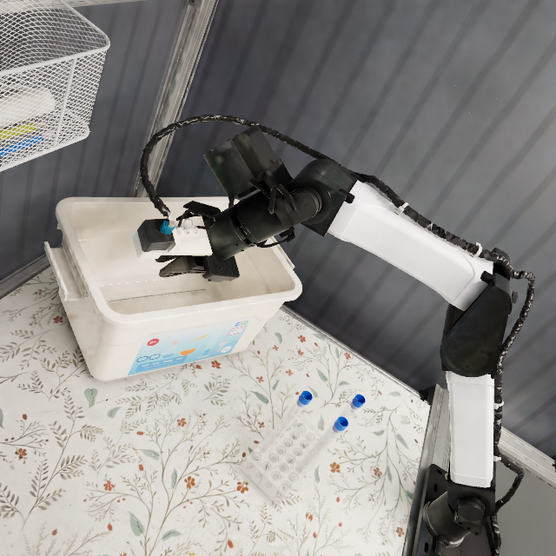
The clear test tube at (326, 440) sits 70.8 centimeters from the camera.
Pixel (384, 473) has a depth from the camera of 87.1 centimeters.
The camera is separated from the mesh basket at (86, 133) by 58.2 centimeters.
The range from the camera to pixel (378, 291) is 102.4 centimeters.
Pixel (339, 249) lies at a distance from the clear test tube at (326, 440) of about 40.8 centimeters.
